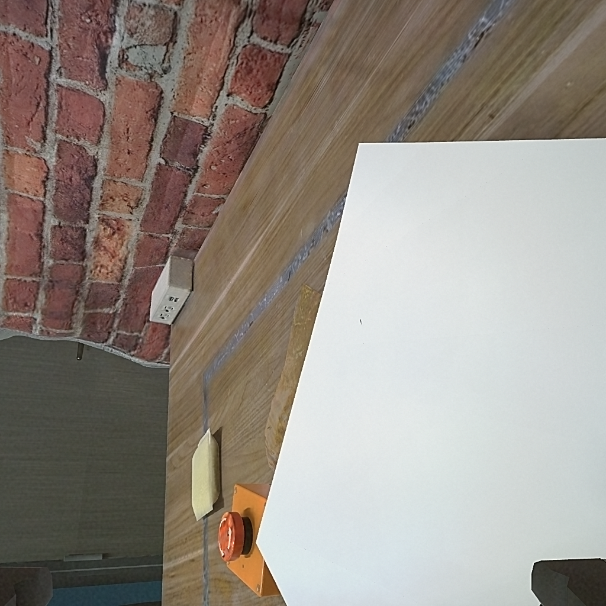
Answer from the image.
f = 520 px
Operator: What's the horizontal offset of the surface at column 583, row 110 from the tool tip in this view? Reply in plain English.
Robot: 15.8cm to the right to line up with the surface at column 583, row 110.
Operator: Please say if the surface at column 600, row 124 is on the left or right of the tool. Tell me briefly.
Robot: I'd say right.
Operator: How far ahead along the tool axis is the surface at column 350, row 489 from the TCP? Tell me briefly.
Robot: 19.2cm or so.
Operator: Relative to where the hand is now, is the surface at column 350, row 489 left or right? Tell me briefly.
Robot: Right, that's it.
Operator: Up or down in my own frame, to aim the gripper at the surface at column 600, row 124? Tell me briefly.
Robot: Go up.
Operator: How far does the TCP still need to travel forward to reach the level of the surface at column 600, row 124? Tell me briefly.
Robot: 18.6cm.
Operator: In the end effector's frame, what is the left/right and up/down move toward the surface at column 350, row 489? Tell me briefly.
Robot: Move 3.0cm to the right and 5.0cm down.
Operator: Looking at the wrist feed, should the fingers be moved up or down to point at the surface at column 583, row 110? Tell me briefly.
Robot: Up, toward the surface at column 583, row 110.
